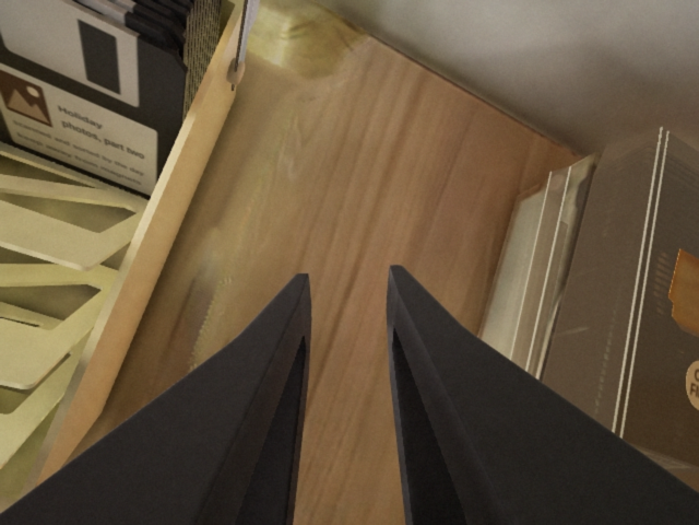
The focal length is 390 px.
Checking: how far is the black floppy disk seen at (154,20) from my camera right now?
about 0.14 meters

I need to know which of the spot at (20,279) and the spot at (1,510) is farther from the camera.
the spot at (20,279)

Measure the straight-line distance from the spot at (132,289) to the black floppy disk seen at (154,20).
about 0.11 meters

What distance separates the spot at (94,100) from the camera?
about 0.17 meters

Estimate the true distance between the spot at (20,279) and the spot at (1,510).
about 0.09 meters

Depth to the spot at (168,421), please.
about 0.04 meters

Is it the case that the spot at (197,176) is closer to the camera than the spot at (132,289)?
no

